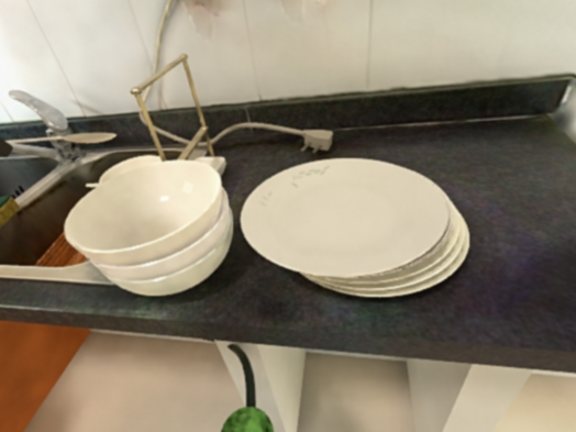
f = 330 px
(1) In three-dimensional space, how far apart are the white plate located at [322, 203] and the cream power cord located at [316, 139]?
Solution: 210mm
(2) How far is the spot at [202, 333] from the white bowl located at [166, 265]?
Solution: 92mm
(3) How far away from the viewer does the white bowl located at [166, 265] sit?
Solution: 282mm
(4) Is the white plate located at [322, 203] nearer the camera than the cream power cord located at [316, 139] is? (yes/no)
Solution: yes
